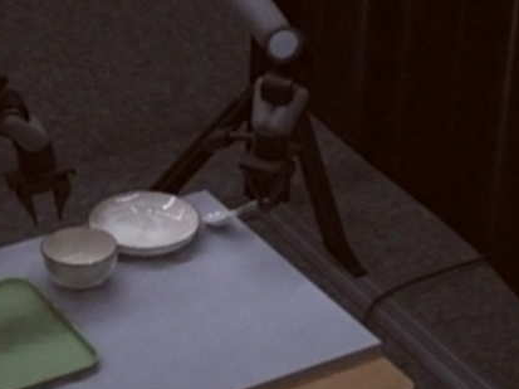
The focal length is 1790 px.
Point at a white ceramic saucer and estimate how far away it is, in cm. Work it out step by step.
Pixel: (147, 220)
Opposite edges: (88, 223), (199, 223)
Apparent size = 199 - 88 = 111 px
Actual size: about 17.7 cm
Distance from the camera = focal length * actual size / apparent size = 1790 * 17.7 / 111 = 285.4 cm
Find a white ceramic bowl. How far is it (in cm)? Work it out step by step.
Pixel: (81, 246)
Opposite edges: (43, 259), (115, 259)
Apparent size = 115 - 43 = 72 px
Actual size: about 10.9 cm
Distance from the camera = focal length * actual size / apparent size = 1790 * 10.9 / 72 = 271.0 cm
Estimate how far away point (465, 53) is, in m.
3.914
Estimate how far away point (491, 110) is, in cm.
387.5
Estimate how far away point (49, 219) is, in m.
4.081
